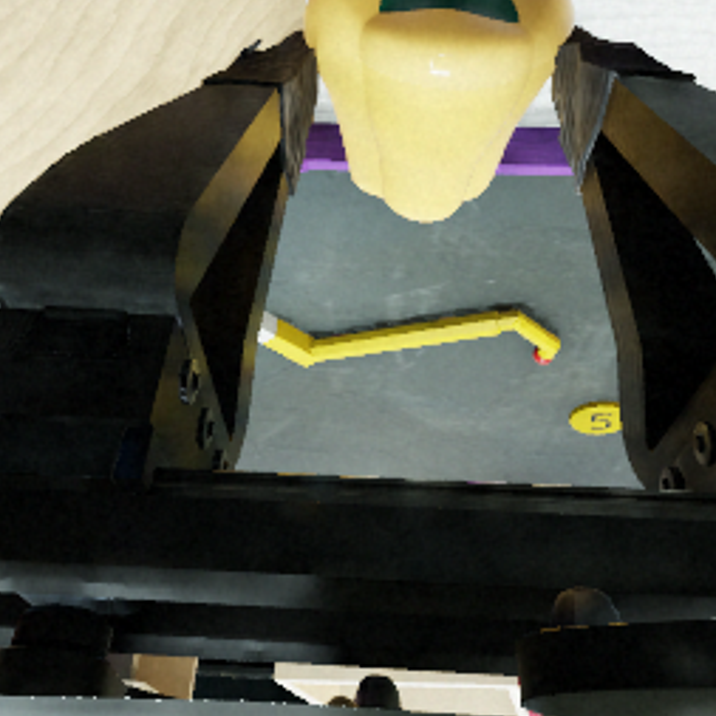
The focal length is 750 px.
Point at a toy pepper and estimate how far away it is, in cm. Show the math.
Location: (391, 83)
Opposite edges: (308, 0), (520, 120)
Span in pixels = sqrt((520 - 308)**2 + (120 - 0)**2) = 244 px
Actual span ~ 4.5 cm
Distance = focal length * actual span / span in pixels = 750 * 4.5 / 244 = 13.8 cm
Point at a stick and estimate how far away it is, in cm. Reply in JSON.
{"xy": [547, 343], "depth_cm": 26.5}
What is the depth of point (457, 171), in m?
0.15
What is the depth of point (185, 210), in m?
0.08
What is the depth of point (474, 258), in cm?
24.2
